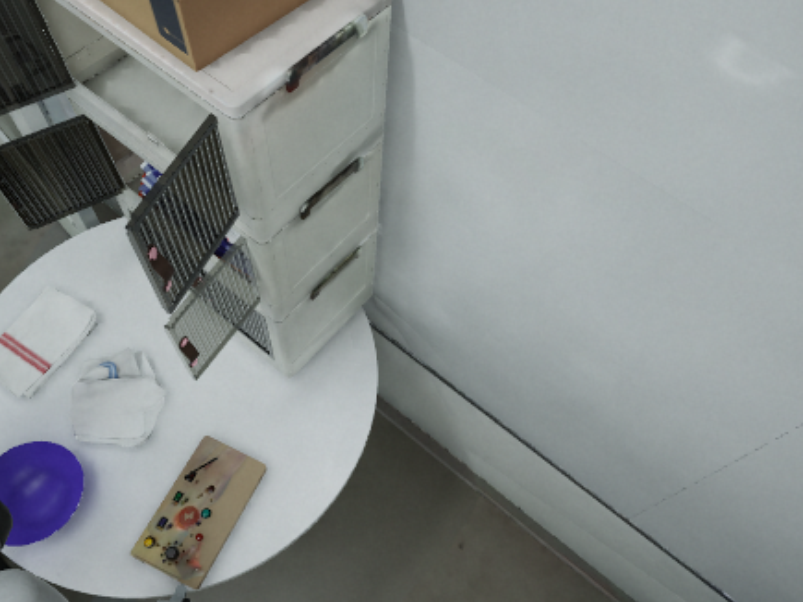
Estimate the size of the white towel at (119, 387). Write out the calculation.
Physical size ≈ 19.7 cm
Edge pixels: (112, 443), (125, 349)
Size in the image = √((125 − 112)² + (443 − 349)²) = 95 px
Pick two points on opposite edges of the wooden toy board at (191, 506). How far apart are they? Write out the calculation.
Physical size ≈ 15.0 cm
Edge pixels: (168, 493), (232, 529)
Size in the image = √((232 − 168)² + (529 − 493)²) = 73 px
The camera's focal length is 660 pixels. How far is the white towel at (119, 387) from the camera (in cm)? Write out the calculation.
Depth = focal length × physical size ÷ size in the image = 660 × 19.7 ÷ 95 = 136.9 cm
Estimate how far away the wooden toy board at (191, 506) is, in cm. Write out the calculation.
Depth = focal length × physical size ÷ size in the image = 660 × 15.0 ÷ 73 = 135.6 cm
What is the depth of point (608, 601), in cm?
201.1
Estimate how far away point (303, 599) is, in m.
1.941
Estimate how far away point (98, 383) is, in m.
1.345
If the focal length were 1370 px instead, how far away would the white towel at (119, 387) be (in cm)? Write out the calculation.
Depth = focal length × physical size ÷ size in the image = 1370 × 19.7 ÷ 95 = 284.1 cm
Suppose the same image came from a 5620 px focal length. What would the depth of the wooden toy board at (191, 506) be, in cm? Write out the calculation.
Depth = focal length × physical size ÷ size in the image = 5620 × 15.0 ÷ 73 = 1154.8 cm
